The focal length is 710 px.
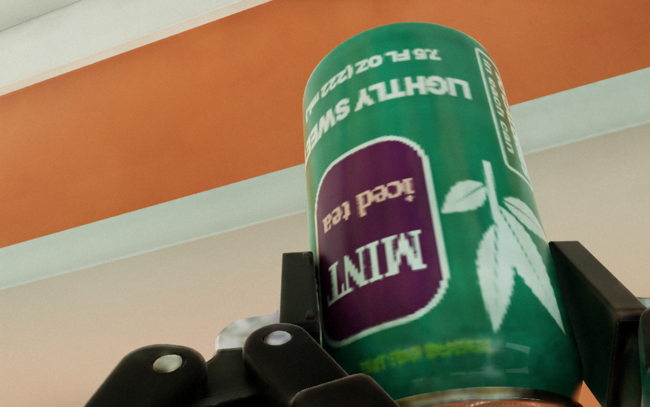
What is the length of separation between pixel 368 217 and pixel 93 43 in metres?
0.69

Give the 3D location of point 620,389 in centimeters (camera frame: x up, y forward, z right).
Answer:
(-3.5, 13.3, 5.6)

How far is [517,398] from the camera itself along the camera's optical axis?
125mm

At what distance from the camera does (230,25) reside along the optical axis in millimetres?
713

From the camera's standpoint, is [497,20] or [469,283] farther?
[497,20]

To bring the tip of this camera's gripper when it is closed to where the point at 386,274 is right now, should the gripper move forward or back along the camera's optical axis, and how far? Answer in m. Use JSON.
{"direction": "back", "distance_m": 0.030}

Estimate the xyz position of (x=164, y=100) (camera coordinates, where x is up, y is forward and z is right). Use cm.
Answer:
(10.1, 68.9, -15.7)

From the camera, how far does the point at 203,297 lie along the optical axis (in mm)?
366

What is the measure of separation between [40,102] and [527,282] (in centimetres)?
73.1

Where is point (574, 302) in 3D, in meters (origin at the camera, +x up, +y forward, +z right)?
(-0.021, 0.149, 0.053)

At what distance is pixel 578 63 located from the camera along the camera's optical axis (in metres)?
0.53

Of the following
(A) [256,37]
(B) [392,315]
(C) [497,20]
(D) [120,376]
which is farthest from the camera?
(A) [256,37]

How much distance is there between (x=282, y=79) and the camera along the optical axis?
2.100 feet

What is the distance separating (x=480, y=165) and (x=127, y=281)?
0.24m

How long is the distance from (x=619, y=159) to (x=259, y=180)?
15.1 centimetres

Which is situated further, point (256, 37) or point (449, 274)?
point (256, 37)

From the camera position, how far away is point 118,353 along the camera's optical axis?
429 millimetres

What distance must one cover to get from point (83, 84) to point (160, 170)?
0.19 m

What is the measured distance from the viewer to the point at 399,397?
12.9 centimetres

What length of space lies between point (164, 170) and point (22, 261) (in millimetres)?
290

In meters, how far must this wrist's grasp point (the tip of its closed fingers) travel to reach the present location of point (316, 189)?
0.03

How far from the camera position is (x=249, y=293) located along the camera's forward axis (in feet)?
1.20

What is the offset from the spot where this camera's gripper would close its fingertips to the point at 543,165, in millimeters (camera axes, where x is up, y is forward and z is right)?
(33, 107, 61)

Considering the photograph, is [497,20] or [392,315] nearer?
[392,315]

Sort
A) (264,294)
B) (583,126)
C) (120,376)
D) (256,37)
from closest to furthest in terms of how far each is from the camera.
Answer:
(120,376) → (583,126) → (264,294) → (256,37)

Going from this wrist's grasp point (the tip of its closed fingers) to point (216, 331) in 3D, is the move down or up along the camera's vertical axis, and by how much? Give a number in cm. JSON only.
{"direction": "down", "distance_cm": 5.6}

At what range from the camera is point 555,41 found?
1.788ft
